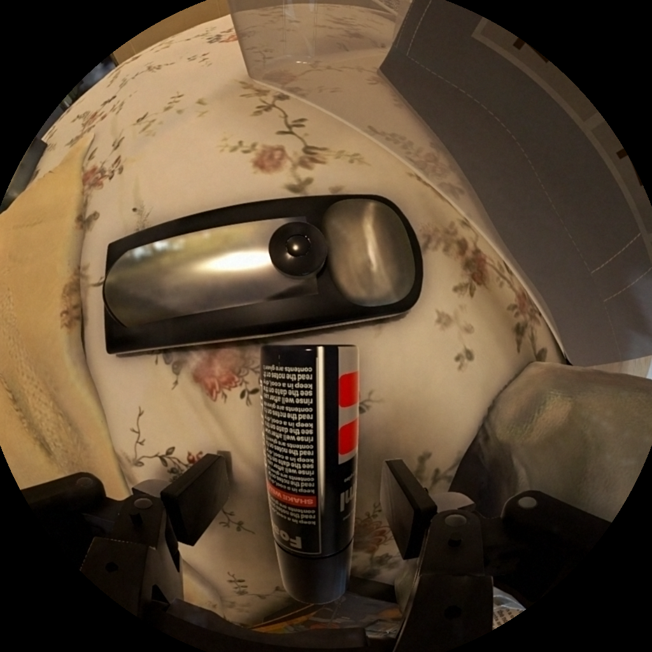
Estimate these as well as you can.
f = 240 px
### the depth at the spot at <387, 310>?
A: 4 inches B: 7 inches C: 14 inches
A: 4 inches

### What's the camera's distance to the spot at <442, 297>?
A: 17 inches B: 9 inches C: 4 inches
C: 4 inches

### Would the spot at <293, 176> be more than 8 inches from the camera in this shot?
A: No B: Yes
A: No

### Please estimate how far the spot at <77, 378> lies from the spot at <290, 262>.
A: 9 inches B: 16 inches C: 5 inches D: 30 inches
C: 5 inches

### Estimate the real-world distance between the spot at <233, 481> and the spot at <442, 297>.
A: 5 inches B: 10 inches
A: 5 inches

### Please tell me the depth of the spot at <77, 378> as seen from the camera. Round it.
3 inches

